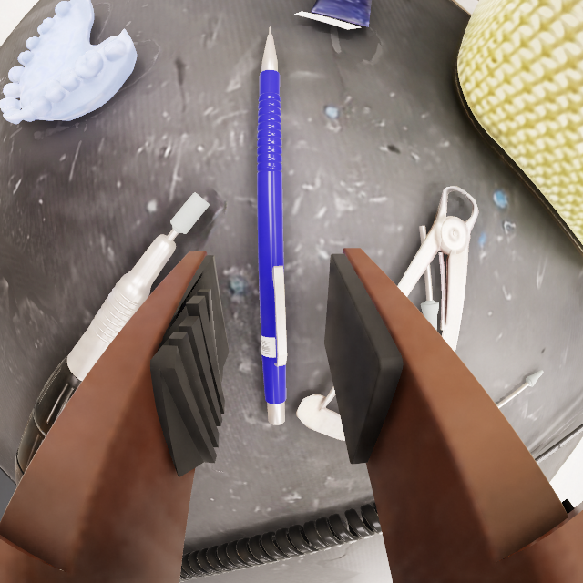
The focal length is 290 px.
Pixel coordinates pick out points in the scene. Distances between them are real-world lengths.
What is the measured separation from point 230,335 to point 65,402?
2.64 inches

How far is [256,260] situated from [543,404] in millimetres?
173

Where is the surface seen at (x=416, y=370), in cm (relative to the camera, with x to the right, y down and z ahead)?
(1.4, 0.9, 2.9)

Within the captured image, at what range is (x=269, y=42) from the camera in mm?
76

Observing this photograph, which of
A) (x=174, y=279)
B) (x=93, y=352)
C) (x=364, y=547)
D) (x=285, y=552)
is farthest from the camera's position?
(x=364, y=547)

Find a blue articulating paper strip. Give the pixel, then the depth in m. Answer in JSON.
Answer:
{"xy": [347, 13], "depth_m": 0.074}

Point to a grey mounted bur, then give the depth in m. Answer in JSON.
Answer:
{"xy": [186, 221], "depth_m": 0.078}

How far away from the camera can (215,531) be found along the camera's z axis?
0.11m

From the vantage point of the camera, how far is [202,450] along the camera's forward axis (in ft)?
0.14

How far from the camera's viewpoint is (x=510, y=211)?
0.09 metres

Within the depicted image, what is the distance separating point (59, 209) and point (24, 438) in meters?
0.10

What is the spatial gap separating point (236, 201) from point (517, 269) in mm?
118

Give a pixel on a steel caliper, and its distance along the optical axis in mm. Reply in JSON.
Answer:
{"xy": [447, 228], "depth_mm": 87}

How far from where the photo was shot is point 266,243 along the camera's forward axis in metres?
0.09

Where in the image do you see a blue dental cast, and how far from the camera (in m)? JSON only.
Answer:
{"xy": [62, 90], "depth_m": 0.063}

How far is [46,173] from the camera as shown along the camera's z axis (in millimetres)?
83

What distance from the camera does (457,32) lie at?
0.08m

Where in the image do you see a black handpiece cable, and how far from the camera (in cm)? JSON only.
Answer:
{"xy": [298, 536], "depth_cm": 10.1}

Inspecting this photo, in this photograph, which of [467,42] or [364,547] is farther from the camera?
[364,547]

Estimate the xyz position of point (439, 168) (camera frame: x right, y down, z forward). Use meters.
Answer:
(0.055, -0.045, 0.091)

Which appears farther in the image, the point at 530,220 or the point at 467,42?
the point at 530,220

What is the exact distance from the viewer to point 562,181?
0.222 feet
